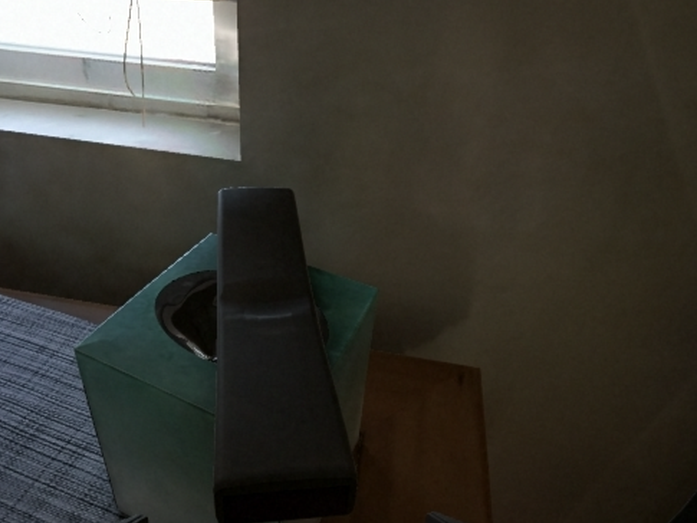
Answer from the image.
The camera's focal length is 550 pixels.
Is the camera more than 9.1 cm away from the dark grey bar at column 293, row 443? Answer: Yes.
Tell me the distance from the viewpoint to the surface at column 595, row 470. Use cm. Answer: 60.7 cm.
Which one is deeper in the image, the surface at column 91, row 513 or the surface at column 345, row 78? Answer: The surface at column 345, row 78.
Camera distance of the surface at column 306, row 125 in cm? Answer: 42.7 cm.
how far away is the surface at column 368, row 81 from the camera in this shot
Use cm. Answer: 40.0 cm.
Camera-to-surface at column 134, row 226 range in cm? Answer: 50.7 cm.
